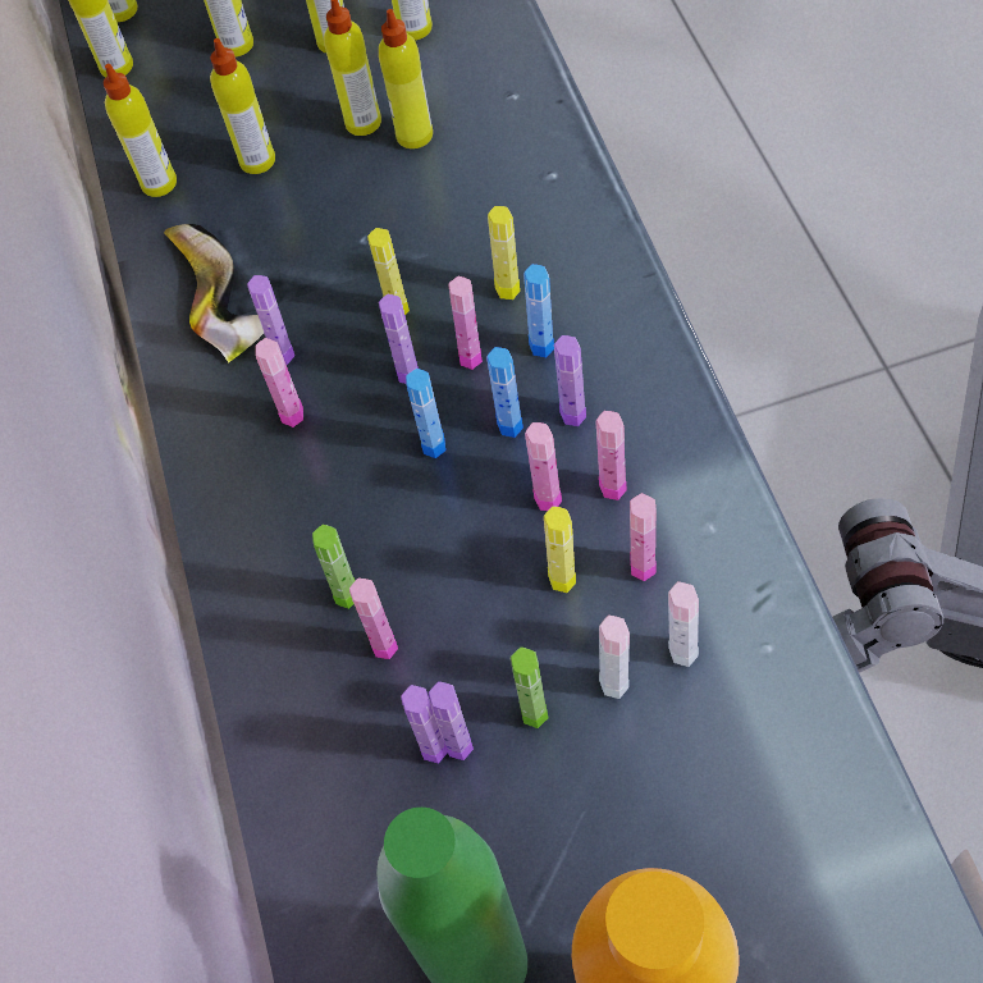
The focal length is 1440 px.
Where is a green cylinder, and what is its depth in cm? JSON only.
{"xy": [452, 869], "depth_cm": 56.4}
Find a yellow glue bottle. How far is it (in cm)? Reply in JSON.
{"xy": [350, 54], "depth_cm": 99.2}
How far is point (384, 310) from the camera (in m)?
0.882
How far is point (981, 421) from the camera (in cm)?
184.0
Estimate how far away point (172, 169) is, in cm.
105.5
